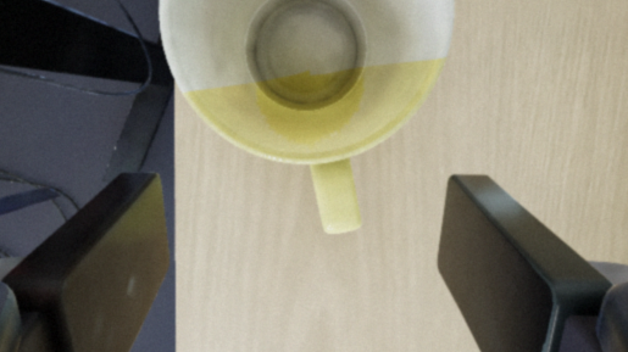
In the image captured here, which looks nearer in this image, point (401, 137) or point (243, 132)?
point (243, 132)

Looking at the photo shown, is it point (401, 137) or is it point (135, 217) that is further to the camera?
point (401, 137)

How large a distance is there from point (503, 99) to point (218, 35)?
16.7 cm

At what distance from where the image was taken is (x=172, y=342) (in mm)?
1094

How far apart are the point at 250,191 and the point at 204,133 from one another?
0.148 ft

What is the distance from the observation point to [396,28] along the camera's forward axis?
0.18m

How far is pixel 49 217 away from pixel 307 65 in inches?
41.39

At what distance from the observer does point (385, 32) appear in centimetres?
19.6

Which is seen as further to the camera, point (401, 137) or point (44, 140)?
point (44, 140)

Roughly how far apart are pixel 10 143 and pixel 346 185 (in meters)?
1.13

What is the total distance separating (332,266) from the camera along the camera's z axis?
0.864 feet

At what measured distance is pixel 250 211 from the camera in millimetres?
257

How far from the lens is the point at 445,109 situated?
0.25m

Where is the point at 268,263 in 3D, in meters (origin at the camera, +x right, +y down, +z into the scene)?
(-0.029, 0.055, 0.263)

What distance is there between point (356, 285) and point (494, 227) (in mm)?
213

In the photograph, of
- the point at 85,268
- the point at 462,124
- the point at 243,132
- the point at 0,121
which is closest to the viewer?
the point at 85,268

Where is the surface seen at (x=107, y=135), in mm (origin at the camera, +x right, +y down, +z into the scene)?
(-505, -99, 1000)

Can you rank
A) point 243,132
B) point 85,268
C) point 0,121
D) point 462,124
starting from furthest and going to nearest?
point 0,121 → point 462,124 → point 243,132 → point 85,268

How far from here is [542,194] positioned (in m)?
0.26

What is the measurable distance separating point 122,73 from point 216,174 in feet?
1.73

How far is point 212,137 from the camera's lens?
24.9 centimetres

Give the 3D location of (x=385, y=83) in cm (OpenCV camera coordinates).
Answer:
(3.1, -4.1, 18.3)

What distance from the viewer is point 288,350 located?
0.27 meters
